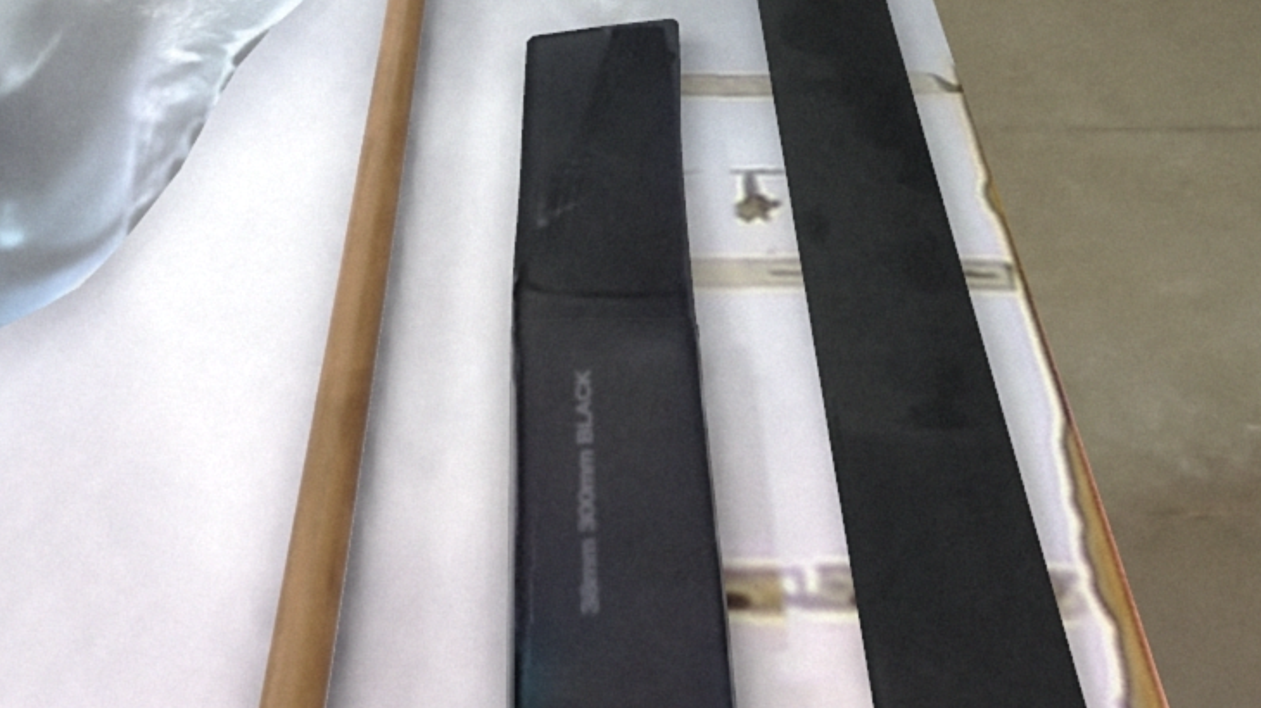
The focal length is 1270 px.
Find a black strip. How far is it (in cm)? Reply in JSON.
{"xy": [600, 211], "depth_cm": 29.9}
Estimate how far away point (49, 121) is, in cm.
29.8
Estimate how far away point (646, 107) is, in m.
0.327
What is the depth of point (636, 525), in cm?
23.5
